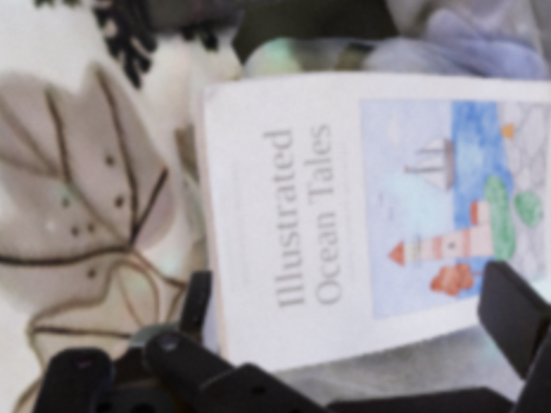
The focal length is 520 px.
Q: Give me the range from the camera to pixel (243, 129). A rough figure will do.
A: Depth: 21 cm.
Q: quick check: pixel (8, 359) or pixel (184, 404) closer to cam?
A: Pixel (184, 404) is closer to the camera.
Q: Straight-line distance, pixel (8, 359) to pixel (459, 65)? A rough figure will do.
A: ~29 cm
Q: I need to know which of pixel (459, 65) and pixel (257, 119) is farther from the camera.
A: pixel (459, 65)
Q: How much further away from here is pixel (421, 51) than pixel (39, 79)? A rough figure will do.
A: 14 cm.
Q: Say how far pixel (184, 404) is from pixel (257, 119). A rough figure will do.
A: 13 cm
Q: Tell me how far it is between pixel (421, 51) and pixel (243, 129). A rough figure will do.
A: The distance is about 15 cm.
